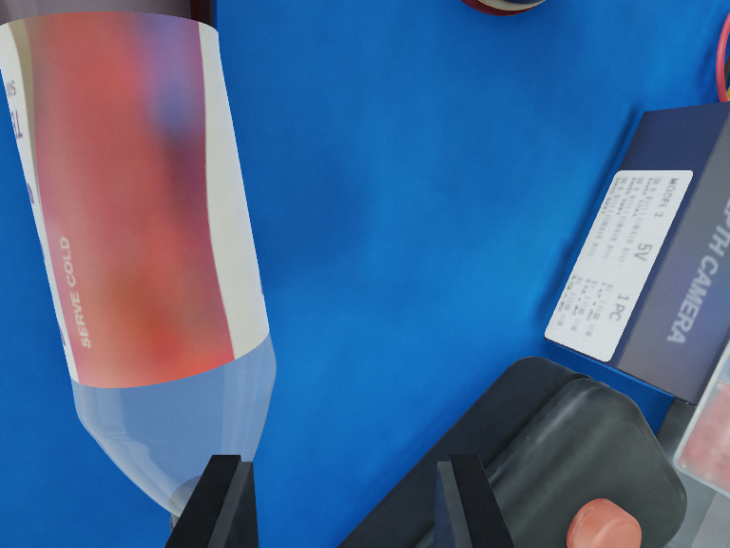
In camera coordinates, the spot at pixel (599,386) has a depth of 23 centimetres.
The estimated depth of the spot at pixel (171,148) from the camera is 14 centimetres.
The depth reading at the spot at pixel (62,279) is 14 centimetres.
